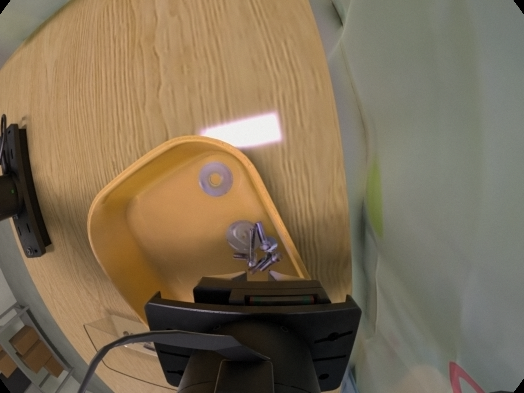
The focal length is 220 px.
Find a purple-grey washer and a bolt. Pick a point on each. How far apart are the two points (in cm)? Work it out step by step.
Purple-grey washer: pixel (203, 177), depth ≈ 19.3 cm
Bolt: pixel (251, 263), depth ≈ 19.7 cm
Offset in the image plane ≈ 9.0 cm
Depth offset = 19.7 − 19.3 = 0.4 cm
Distance = √(offset in the image plane² + depth offset²) = √(9.0² + 0.4²) = 9.0 cm
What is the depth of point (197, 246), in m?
0.210
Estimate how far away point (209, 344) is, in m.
0.048
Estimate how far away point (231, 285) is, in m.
0.105
